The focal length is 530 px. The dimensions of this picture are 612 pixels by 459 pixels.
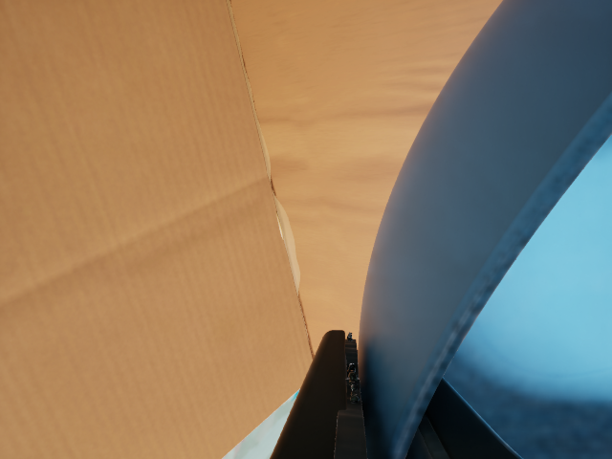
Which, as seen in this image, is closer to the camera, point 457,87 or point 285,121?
point 457,87

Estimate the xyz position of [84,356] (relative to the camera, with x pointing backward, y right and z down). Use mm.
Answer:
(-340, -143, 82)

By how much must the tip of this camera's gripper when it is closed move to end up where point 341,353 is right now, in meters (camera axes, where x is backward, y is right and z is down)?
(0.013, -0.005, -0.003)

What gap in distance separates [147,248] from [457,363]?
27.4 cm

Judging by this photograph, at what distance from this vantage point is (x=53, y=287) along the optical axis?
32.1cm

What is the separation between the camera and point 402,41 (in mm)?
309

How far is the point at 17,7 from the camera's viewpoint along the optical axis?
0.949ft

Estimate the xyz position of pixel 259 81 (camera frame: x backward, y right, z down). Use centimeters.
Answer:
(-40.5, -3.6, -11.3)

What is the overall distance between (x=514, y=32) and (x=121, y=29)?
32.5 cm

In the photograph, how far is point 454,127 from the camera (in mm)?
63

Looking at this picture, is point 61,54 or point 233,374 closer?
point 61,54

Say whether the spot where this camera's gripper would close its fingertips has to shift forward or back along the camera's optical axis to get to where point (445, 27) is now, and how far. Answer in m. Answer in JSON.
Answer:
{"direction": "forward", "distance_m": 0.200}

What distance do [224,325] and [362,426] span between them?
0.376m

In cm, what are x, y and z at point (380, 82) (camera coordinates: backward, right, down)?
(-33.1, 4.6, -9.2)

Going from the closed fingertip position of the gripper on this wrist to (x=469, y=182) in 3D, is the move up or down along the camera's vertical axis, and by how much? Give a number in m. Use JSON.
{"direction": "up", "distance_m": 0.026}

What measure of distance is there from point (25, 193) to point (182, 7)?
6.44 inches

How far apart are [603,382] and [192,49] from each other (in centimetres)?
32.2

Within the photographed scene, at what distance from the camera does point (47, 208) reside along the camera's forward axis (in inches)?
12.31

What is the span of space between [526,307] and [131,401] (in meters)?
0.313

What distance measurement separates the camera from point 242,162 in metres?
0.417

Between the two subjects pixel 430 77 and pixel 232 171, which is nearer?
pixel 430 77

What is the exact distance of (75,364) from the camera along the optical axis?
33.6 cm

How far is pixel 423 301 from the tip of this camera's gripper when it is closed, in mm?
34

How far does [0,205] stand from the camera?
29.4cm

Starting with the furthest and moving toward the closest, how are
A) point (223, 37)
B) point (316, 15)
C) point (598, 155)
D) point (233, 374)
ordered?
point (233, 374) > point (223, 37) > point (316, 15) > point (598, 155)

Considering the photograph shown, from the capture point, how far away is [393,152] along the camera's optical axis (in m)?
0.346

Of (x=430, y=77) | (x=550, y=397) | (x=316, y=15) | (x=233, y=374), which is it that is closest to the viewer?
(x=550, y=397)
